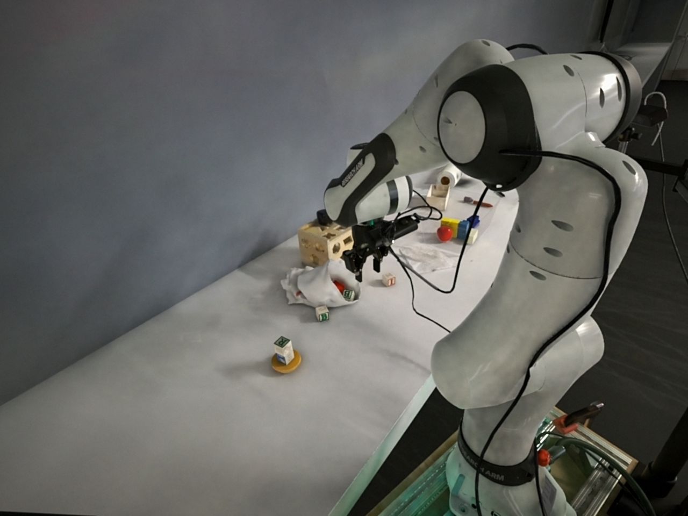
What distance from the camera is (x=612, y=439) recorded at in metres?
1.793

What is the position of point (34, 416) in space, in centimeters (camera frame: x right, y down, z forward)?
(-70.2, 36.0, 83.6)

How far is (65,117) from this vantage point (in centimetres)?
79.8

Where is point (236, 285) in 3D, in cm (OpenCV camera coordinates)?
(-35.7, 9.0, 122.4)

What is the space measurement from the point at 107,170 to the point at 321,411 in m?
0.763

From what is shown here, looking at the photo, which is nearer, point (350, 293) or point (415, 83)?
point (350, 293)

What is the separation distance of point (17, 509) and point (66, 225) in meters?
0.568

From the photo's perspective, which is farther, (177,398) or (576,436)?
(177,398)

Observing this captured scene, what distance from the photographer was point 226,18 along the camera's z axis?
1.004 meters

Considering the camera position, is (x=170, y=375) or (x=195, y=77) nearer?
(x=170, y=375)

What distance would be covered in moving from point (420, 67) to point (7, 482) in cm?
205.6

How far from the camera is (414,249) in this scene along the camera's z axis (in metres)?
1.350

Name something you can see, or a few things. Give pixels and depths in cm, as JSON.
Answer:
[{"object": "crumpled white paper", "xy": [426, 263], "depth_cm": 126.8}]

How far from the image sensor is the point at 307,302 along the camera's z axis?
110.6 cm

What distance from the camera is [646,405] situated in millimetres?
1937

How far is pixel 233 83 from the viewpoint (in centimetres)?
107.8

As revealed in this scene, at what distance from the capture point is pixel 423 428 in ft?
6.205

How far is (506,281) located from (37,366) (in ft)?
3.530
